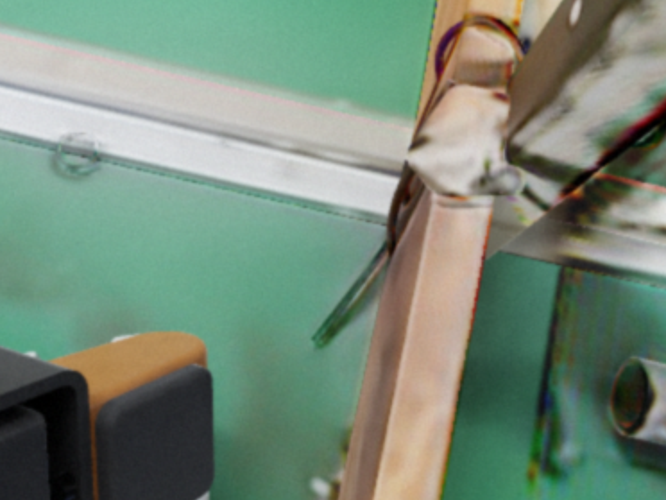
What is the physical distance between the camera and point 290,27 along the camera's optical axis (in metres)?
0.311

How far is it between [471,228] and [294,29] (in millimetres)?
157

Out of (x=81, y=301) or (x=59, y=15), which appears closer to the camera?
(x=81, y=301)

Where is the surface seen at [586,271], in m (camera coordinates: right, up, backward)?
(0.103, -0.009, -0.293)

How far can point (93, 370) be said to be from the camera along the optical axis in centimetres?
11.2

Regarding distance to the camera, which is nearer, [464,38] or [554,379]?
[464,38]

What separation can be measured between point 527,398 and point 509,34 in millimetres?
142

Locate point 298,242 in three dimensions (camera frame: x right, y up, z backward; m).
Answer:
(-0.014, 0.003, -0.286)

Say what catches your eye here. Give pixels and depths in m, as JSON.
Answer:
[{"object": "wooden board", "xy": [394, 438], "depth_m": 0.182}]

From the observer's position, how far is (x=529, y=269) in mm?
291

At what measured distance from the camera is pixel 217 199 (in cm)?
28.7

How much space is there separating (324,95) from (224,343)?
11.1 centimetres

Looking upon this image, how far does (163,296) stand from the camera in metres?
0.277

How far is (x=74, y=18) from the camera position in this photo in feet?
0.995

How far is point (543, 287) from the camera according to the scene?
0.290m

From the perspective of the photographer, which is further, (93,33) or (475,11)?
(93,33)

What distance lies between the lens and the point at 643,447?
279 mm
